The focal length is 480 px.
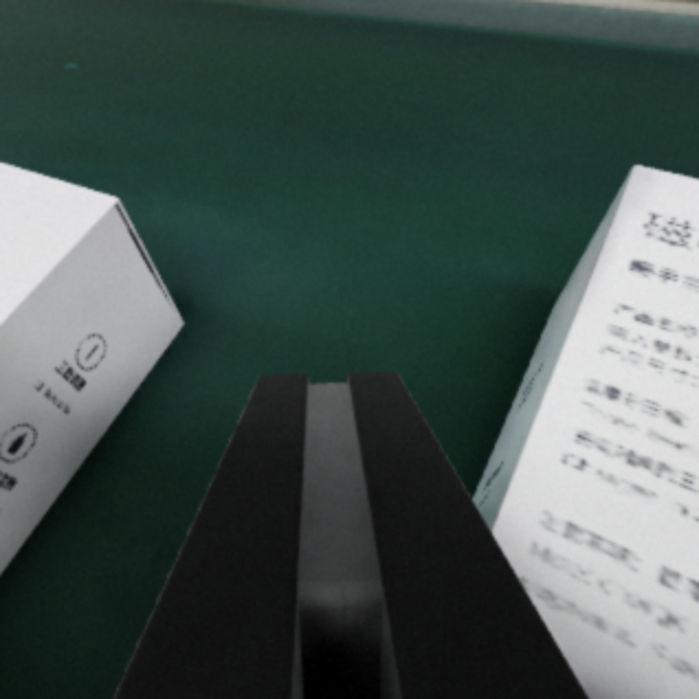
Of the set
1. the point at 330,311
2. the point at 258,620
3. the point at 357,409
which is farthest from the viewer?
the point at 330,311

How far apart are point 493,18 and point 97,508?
0.231 meters

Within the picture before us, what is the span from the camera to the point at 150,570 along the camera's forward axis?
0.312ft

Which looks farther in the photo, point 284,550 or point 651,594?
point 651,594

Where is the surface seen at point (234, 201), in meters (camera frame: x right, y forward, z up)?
(-0.039, 0.160, 0.048)

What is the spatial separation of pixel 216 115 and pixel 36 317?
0.132 m

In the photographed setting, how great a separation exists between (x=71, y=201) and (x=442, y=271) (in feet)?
0.310

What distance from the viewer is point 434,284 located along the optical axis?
0.138 meters

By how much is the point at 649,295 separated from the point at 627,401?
2.0 centimetres

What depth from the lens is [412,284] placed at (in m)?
0.138

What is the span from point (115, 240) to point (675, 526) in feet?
0.347

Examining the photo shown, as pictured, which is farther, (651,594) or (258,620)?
(651,594)

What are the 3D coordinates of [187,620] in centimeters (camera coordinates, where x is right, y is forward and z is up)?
(-0.9, 2.4, -1.5)

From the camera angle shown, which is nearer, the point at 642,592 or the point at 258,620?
the point at 258,620

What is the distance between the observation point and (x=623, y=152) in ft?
0.548

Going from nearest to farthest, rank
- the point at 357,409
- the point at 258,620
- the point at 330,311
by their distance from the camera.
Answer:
the point at 258,620 → the point at 357,409 → the point at 330,311

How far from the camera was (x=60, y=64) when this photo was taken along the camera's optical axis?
213 millimetres

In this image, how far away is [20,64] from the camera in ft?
0.705

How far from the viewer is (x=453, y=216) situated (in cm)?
15.3

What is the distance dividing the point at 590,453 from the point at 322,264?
0.316ft

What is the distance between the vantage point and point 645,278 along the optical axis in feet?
0.266

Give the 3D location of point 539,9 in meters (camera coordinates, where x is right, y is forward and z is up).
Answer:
(0.071, 0.204, 0.129)

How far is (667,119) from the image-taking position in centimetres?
17.6
